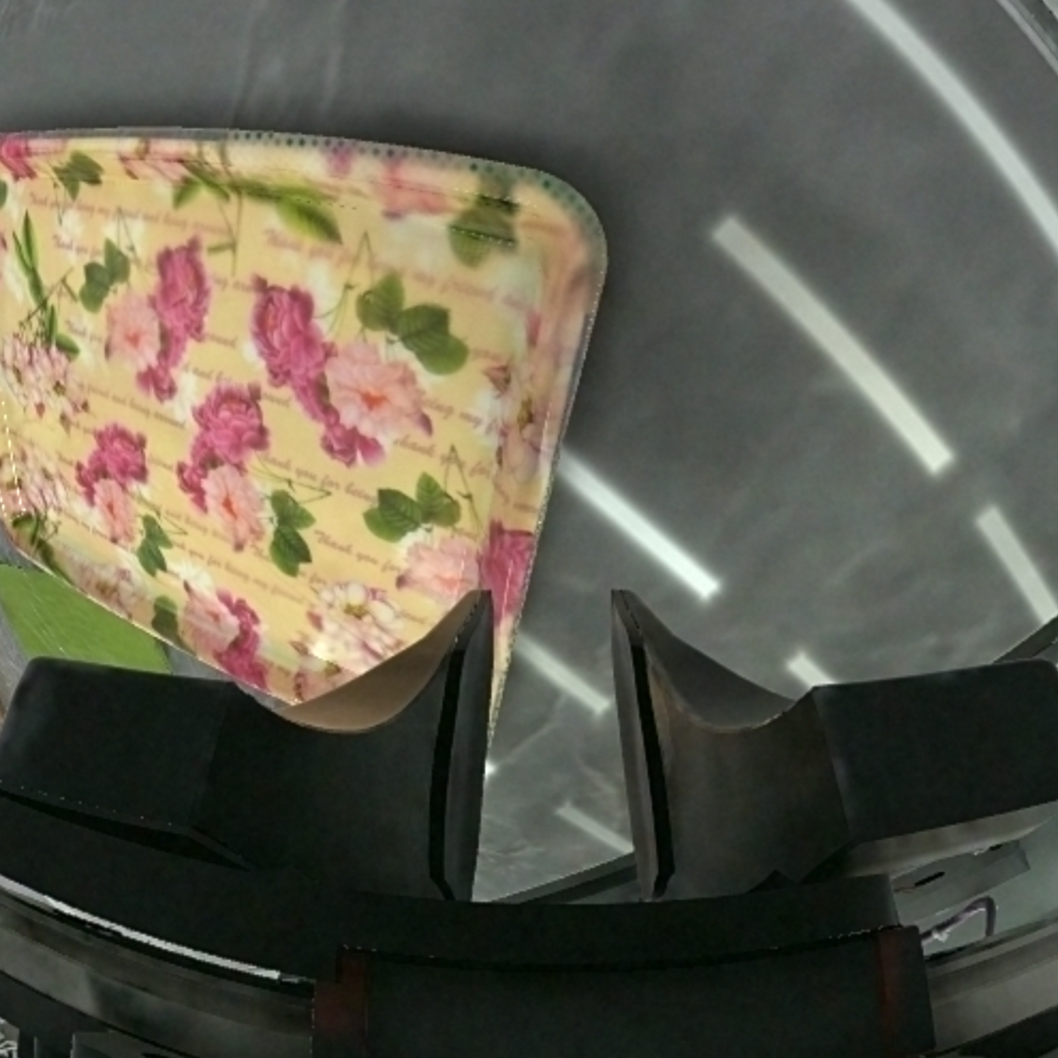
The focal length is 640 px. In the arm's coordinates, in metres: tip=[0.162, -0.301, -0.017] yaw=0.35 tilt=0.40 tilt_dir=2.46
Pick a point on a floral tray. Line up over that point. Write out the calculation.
Floral tray: at (197, 479)
Where the gripper would land: (591, 483)
Gap right in the image ≈ -0.151 m
Gap up in the image ≈ -0.010 m
Image right, in the arm's axes = (cos(yaw), sin(yaw)) = (cos(0.35), sin(0.35)) = (0.939, 0.343)
Image up, in the arm's axes = (-sin(yaw), cos(yaw)) = (-0.343, 0.939)
Move = gap right × image right + gap up × image up = -0.151 × (0.939, 0.343) + (-0.010) × (-0.343, 0.939) = (-0.138, -0.061) m
New position = tip + move = (0.162, -0.301) + (-0.138, -0.061) = (0.024, -0.362) m
Length of the move = √((-0.138)² + (-0.061)²) = 0.151 m
Lined up already (within 0.02 m)? 0.151 ≥ 0.02, so no
